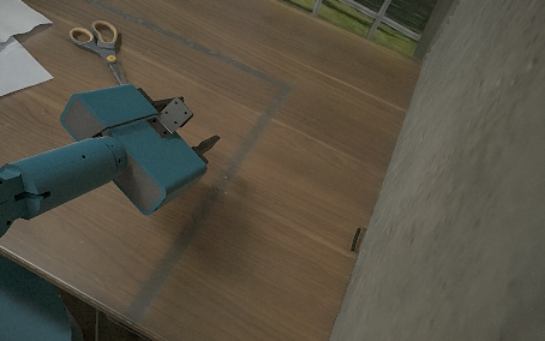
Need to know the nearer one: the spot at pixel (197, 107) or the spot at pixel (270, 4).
The spot at pixel (197, 107).
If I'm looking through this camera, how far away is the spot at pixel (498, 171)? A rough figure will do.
Around 0.28 m.
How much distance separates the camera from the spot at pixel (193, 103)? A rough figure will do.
Around 0.70 m.
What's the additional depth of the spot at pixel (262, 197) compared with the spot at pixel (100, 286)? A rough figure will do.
Around 0.12 m.
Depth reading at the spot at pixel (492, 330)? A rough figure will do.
Around 0.20 m.
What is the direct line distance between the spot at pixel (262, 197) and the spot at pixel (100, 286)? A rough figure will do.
Around 0.25 m.
